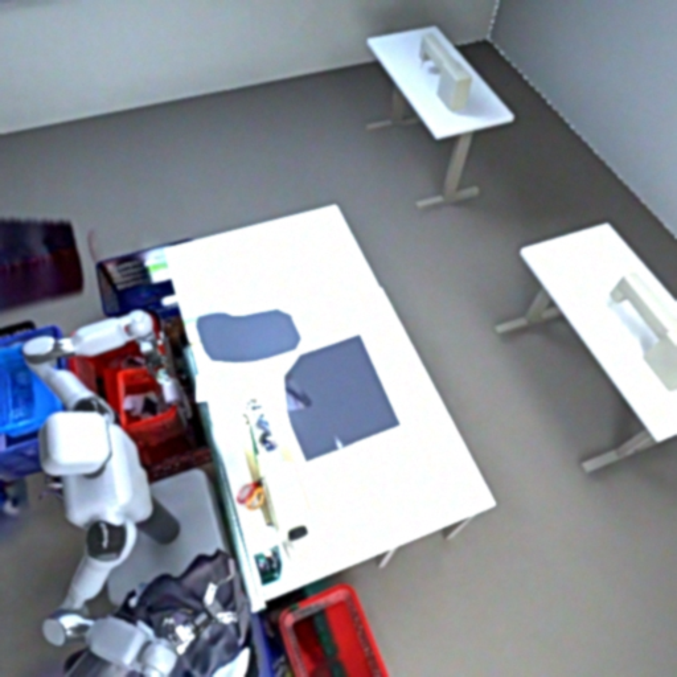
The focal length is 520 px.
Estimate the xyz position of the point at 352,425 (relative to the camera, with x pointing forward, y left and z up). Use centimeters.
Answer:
(217.8, -5.8, -36.3)

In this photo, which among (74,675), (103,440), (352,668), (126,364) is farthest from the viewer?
(126,364)

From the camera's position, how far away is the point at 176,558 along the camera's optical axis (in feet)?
7.615

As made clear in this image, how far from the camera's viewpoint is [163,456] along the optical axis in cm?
282.7

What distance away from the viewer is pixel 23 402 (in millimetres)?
2569

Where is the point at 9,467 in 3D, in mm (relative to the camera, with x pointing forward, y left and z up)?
(2375, 1500, -589)

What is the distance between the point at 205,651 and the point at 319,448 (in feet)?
2.672

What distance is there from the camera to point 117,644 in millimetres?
1519

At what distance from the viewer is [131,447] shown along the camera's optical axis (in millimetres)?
1757

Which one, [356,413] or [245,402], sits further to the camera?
[356,413]

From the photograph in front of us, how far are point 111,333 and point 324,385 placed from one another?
88.1 centimetres

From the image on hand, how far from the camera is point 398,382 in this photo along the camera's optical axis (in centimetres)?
229.9

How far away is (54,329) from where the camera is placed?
259.8cm

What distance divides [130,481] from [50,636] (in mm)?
517

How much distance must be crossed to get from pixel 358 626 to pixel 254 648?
1.597 feet

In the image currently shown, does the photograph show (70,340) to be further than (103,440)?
Yes

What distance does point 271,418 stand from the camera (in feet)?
7.195
